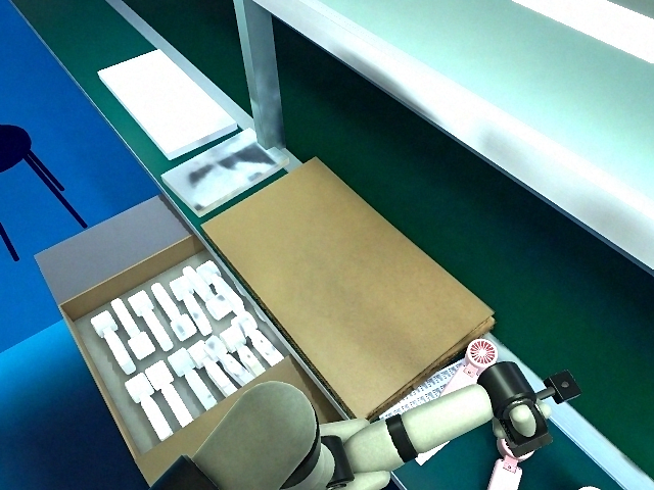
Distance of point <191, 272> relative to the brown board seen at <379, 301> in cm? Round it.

53 cm

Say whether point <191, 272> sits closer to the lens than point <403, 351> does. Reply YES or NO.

NO

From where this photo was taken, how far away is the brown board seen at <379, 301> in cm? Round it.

116 cm

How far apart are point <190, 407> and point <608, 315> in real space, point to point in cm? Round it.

98 cm

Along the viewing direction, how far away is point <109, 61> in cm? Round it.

188 cm

